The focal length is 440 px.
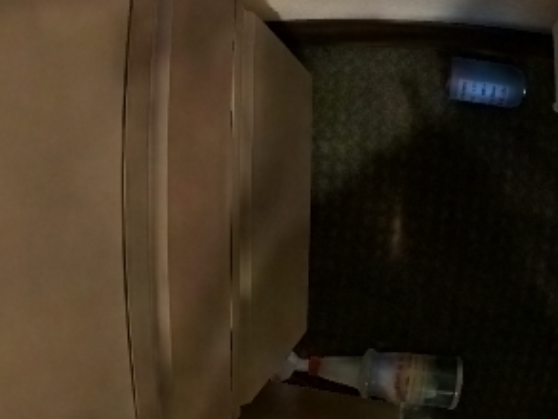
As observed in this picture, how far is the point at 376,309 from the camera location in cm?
69.9

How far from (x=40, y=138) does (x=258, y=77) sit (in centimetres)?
27.9

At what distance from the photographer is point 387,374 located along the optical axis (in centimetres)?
62.4

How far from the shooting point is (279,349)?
0.505m

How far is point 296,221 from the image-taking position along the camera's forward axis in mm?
564

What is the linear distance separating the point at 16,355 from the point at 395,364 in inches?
23.27

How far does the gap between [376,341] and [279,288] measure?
0.292 meters

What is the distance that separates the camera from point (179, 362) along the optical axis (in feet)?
0.900

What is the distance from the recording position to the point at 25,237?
5.98 inches

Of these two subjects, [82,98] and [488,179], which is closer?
[82,98]

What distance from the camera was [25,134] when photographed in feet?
0.494

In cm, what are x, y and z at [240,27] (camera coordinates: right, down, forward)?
(-3.3, -16.1, 36.3)

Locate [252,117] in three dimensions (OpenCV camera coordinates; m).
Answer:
(-0.024, -0.086, 0.399)

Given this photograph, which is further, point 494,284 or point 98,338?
point 494,284

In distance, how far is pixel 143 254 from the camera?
23.6 cm

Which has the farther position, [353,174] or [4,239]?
[353,174]

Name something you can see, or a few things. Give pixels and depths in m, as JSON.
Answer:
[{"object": "blue can", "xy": [490, 77], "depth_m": 0.574}, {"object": "bottle", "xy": [442, 387], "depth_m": 0.593}]

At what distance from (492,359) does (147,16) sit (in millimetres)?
697
